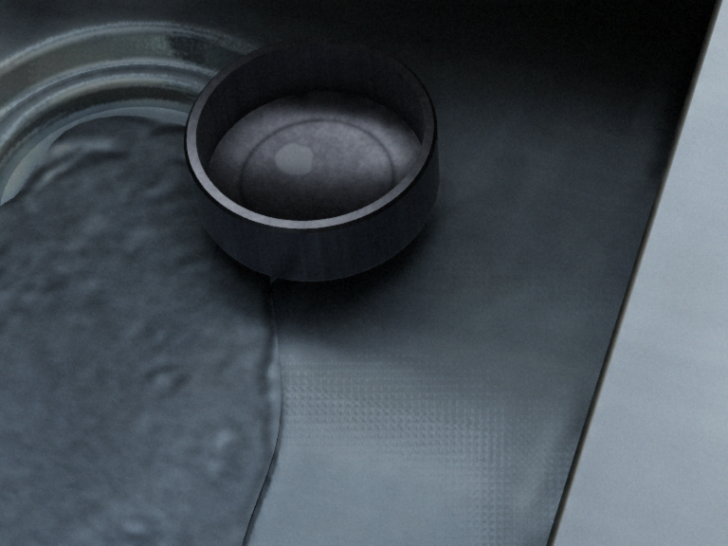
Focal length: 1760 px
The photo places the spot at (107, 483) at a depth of 410 mm.
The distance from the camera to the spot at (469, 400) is 421 mm.
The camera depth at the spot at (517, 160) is 463 mm.
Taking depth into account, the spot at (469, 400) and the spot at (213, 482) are 64 mm apart.
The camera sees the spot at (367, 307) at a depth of 439 mm.
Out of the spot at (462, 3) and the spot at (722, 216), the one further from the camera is the spot at (462, 3).
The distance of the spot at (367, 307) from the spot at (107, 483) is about 78 mm.
